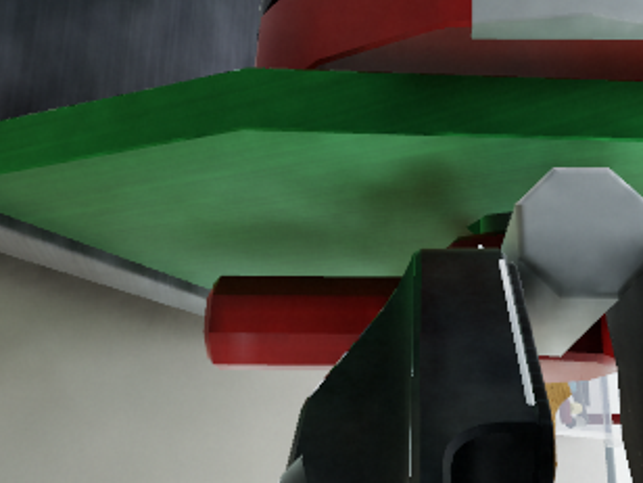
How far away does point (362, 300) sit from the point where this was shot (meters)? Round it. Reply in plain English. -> About 0.11 m.
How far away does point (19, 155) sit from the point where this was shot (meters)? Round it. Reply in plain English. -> About 0.11 m.
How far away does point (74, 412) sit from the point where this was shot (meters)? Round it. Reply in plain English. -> About 0.15 m.
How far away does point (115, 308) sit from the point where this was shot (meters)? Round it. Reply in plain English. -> About 0.16 m.
